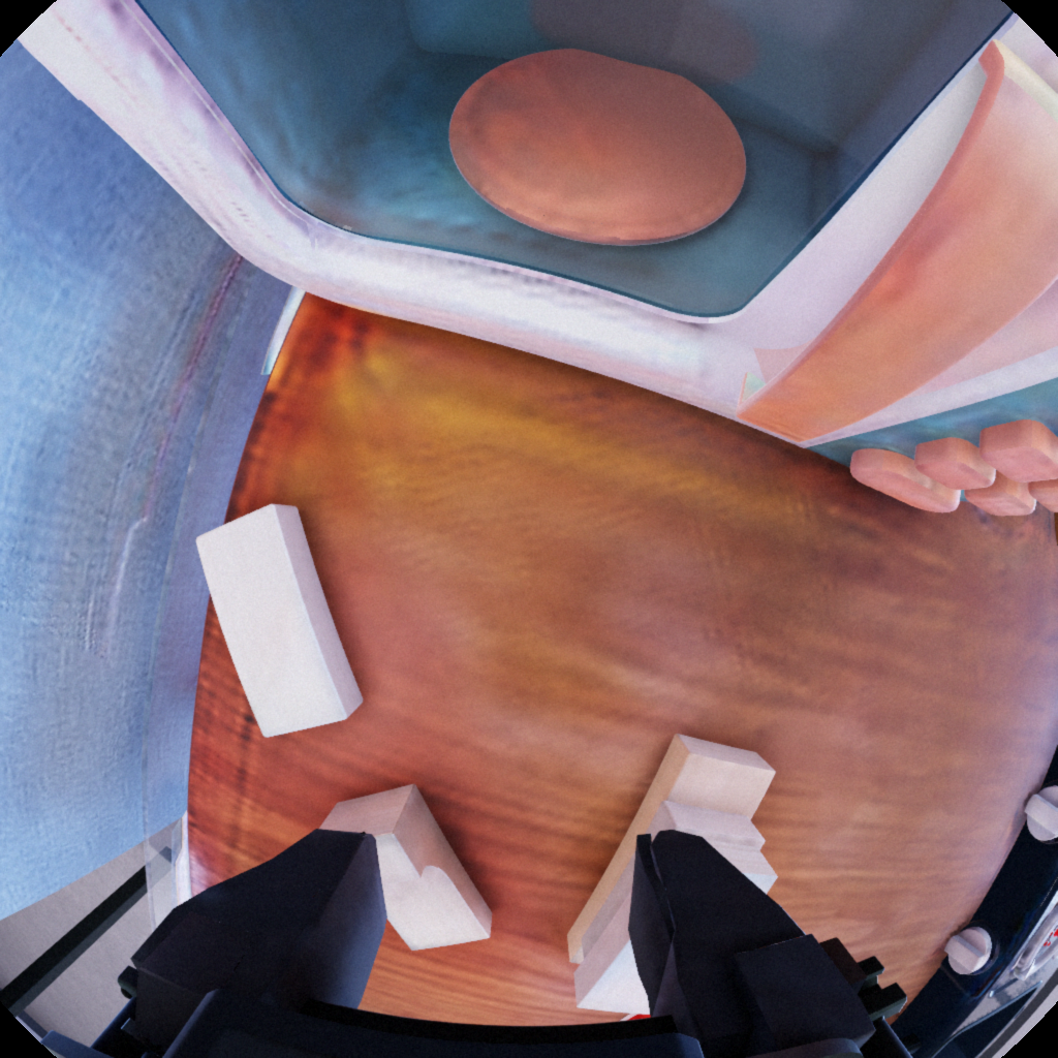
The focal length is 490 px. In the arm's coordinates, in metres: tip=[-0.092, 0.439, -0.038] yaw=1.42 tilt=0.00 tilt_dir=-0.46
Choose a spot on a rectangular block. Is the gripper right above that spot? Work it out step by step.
Rectangular block: at (290, 658)
Going straight down, the gripper lands at: (514, 743)
Gap right in the picture ≈ -0.060 m
Gap up in the picture ≈ 0.028 m
Picture right, in the arm's axes = (cos(yaw), sin(yaw)) = (cos(1.42), sin(1.42)) = (0.150, 0.989)
Picture up, in the arm's axes = (-sin(yaw), cos(yaw)) = (-0.989, 0.150)
Move = gap right · picture right + gap up · picture up = -0.060 · (0.150, 0.989) + 0.028 · (-0.989, 0.150) = (-0.037, -0.055) m
Goal = tip + move = (-0.092, 0.439) + (-0.037, -0.055) = (-0.129, 0.384) m
Length of the move = √((-0.037)² + (-0.055)²) = 0.066 m
Lined up (within 0.02 m)? 0.066 ≥ 0.02, so no
